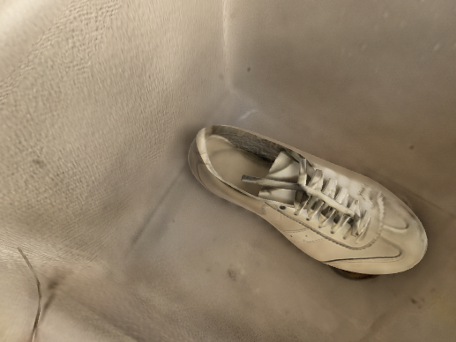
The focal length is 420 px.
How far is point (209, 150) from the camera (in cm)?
42.4
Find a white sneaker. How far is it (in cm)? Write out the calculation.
Location: (377, 234)
Edge pixels: (187, 156), (425, 252)
Apparent size = √((425 - 187)² + (252 - 156)²) = 257 px
Real size ≈ 24.0 cm
Depth = focal length × real size / apparent size = 420 × 24.0 / 257 = 39.2 cm
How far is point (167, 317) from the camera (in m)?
0.37
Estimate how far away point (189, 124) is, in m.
0.44
